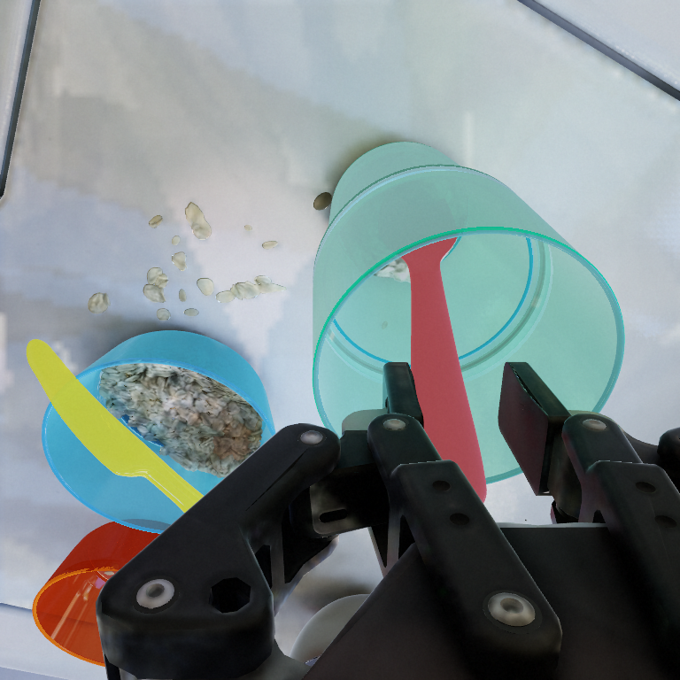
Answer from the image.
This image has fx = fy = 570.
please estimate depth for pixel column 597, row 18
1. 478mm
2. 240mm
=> 2. 240mm
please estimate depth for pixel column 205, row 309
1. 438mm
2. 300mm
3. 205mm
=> 2. 300mm
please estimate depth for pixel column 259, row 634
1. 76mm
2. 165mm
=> 1. 76mm
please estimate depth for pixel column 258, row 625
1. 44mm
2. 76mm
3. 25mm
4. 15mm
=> 2. 76mm
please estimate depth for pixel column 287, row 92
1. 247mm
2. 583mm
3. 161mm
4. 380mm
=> 1. 247mm
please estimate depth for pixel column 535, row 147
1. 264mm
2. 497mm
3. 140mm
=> 1. 264mm
